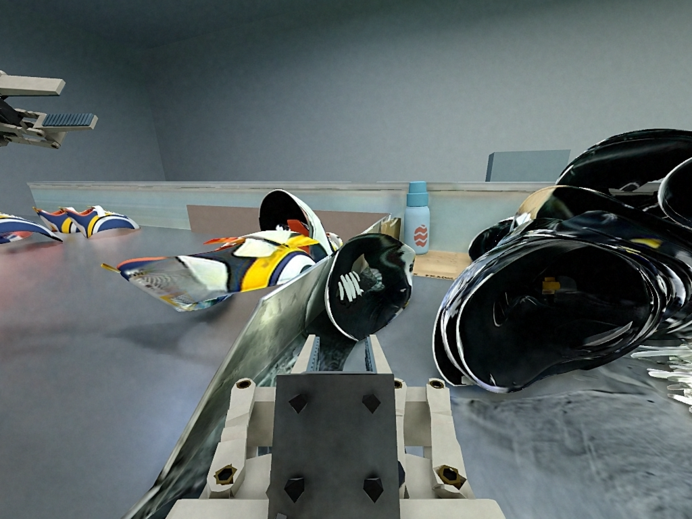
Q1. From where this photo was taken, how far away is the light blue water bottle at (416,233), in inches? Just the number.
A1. 28.7

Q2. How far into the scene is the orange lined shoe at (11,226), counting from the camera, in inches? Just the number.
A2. 30.9

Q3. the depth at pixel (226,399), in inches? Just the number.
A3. 9.2

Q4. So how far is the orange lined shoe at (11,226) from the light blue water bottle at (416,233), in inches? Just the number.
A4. 46.5

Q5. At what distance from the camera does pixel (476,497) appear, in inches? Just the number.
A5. 7.4

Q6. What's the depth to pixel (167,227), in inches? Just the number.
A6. 47.4

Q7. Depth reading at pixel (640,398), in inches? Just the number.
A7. 10.6

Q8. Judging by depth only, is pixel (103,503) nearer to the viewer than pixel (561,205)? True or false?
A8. True

